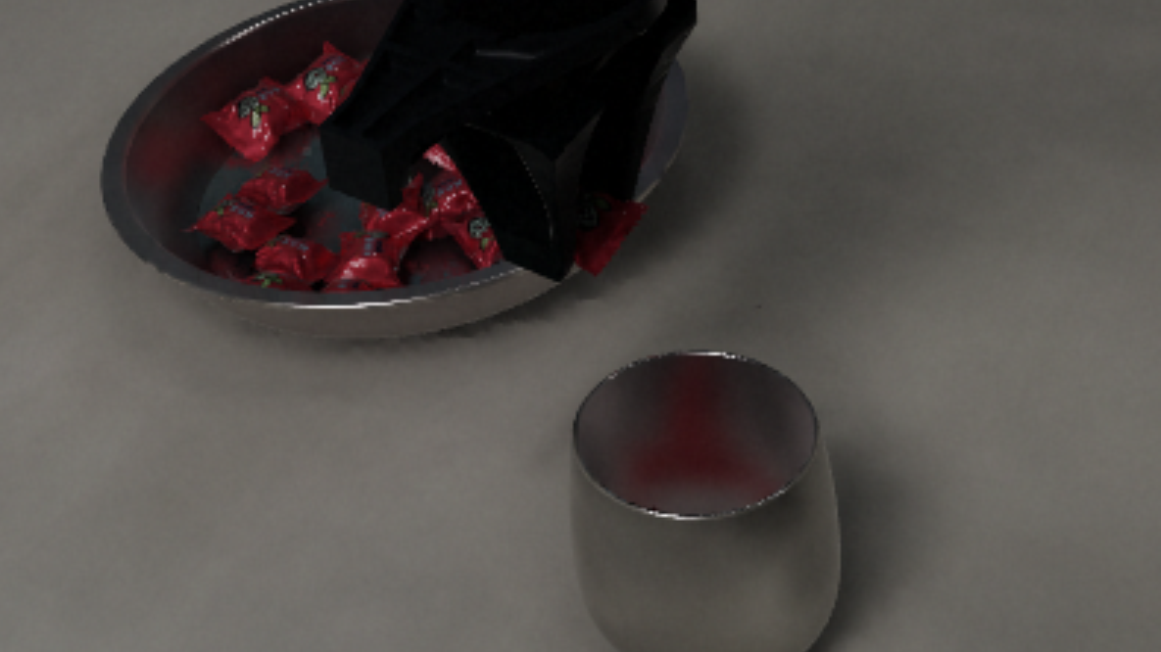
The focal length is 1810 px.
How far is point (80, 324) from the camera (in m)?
0.698
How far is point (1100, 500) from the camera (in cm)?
53.7
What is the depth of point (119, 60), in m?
0.869
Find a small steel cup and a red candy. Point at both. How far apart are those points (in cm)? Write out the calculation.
Small steel cup: pixel (756, 553), depth ≈ 46.7 cm
Red candy: pixel (601, 239), depth ≈ 51.7 cm
Gap in the image plane ≈ 8.4 cm
Depth gap = 51.7 - 46.7 = 5.0 cm
Distance = sqrt(gap in the image plane^2 + depth gap^2) = sqrt(8.4^2 + 5.0^2) = 9.8 cm
